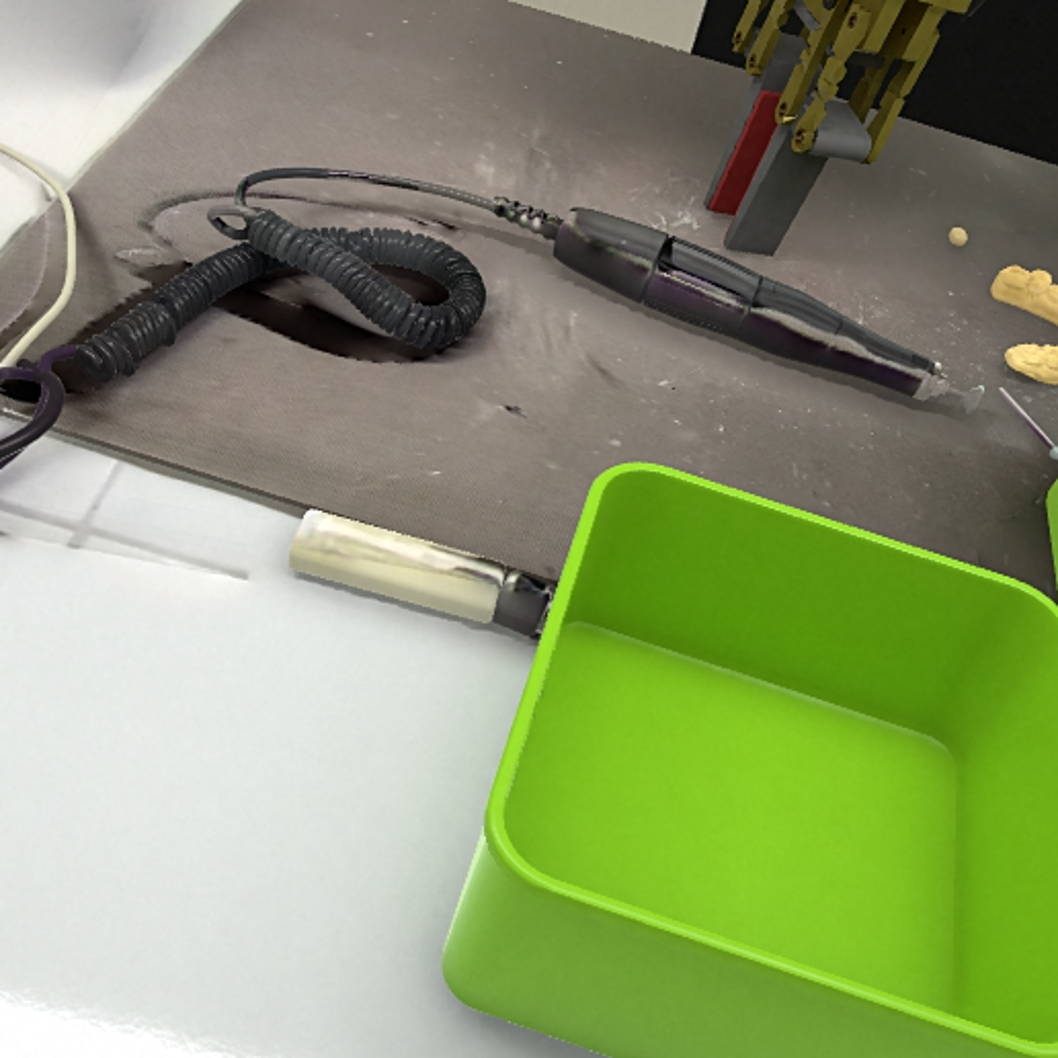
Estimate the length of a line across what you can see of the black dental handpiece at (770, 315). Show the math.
True size: about 20.4 cm
Edge pixels: (492, 204), (980, 399)
Size in pixels = sqrt((980 - 492)^2 + (399 - 204)^2) = 526 px
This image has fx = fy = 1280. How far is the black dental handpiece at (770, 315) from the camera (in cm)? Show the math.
Distance from the camera = focal length * true size / size in pixels = 1280 * 20.4 / 526 = 49.6 cm
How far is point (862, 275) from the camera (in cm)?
55.7
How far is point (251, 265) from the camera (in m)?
0.464
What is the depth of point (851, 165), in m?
0.623
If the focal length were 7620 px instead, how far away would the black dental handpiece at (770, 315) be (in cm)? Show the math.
Distance from the camera = focal length * true size / size in pixels = 7620 * 20.4 / 526 = 295.5 cm
